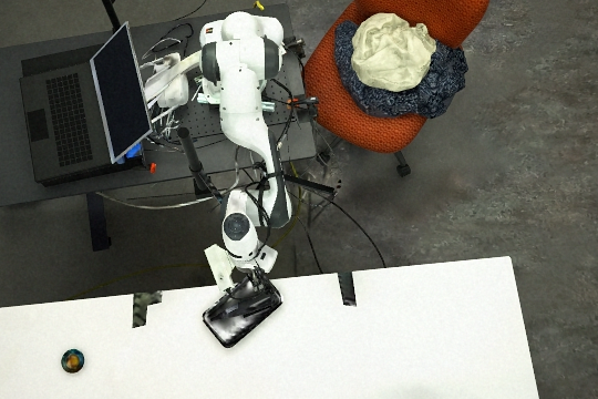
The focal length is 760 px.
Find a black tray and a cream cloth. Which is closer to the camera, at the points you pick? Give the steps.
Black tray: at (225, 331), depth: about 240.9 cm
Cream cloth: at (393, 67), depth: about 278.0 cm
Depths: 240.9 < 278.0
Closer to the camera: black tray
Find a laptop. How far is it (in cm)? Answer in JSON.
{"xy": [96, 118], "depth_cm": 255.8}
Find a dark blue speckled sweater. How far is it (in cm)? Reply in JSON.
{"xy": [424, 100], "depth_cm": 278.9}
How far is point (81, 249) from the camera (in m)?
3.317
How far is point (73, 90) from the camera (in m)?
2.590
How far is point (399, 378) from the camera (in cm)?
234.7
